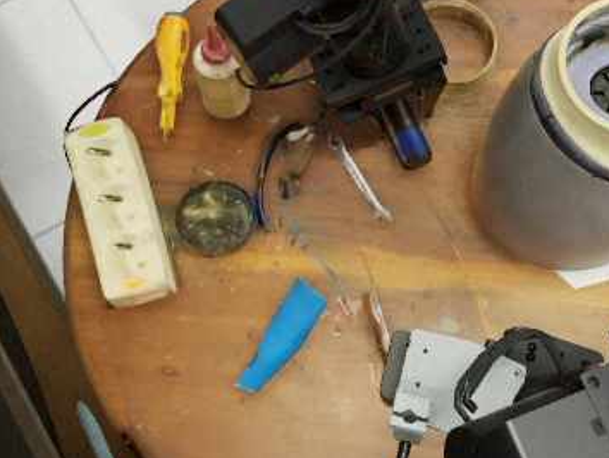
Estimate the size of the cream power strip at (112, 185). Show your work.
Physical size ≈ 16.3 cm
Edges: (96, 120), (143, 302)
Size in the image = √((143 - 96)² + (302 - 120)²) = 188 px
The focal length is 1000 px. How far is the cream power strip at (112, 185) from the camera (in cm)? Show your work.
Distance = focal length × physical size / size in the image = 1000 × 16.3 / 188 = 86.7 cm
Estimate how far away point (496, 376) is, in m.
0.563
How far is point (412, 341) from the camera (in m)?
0.564
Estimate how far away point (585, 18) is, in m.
0.712
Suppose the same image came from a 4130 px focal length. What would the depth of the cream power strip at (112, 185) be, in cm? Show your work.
Distance = focal length × physical size / size in the image = 4130 × 16.3 / 188 = 358.1 cm
